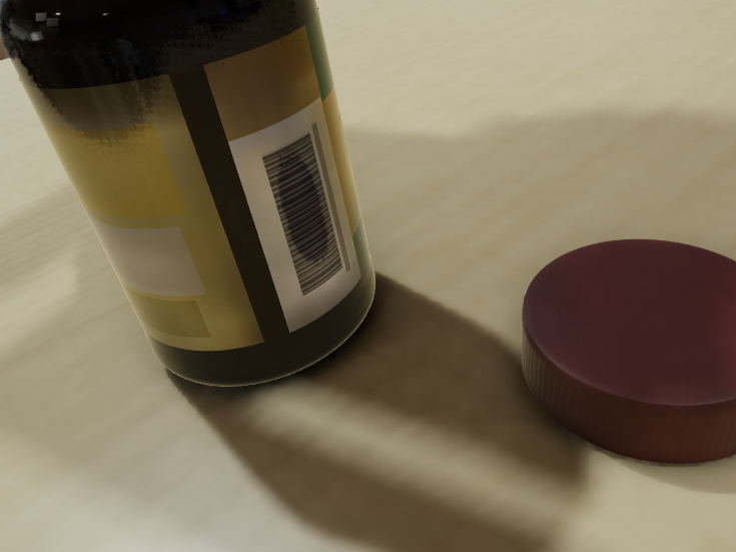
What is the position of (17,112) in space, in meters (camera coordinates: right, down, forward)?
(-0.170, -0.080, 0.296)

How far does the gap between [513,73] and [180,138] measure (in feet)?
0.570

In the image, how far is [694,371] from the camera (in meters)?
0.083

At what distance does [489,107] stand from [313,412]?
135mm

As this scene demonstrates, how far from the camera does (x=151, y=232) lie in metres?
0.092

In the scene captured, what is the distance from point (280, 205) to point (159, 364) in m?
0.050

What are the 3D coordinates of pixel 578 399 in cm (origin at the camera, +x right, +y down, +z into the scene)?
(3.0, 1.8, 8.7)

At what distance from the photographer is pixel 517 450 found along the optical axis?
9.2 cm

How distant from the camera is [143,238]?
9.3 cm

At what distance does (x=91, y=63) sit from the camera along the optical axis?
0.077 metres

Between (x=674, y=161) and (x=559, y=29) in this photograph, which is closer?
(x=674, y=161)

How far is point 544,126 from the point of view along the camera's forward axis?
0.596 feet

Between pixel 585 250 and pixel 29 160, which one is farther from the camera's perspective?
pixel 29 160

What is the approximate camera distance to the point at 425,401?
10.3 cm

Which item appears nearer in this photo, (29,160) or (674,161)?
(674,161)

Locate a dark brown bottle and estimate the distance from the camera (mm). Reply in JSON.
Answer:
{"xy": [218, 206], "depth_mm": 90}

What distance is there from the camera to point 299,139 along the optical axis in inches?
3.61

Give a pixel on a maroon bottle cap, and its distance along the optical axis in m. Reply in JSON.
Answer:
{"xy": [653, 392], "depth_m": 0.081}

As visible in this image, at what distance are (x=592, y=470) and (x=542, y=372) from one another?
15 millimetres
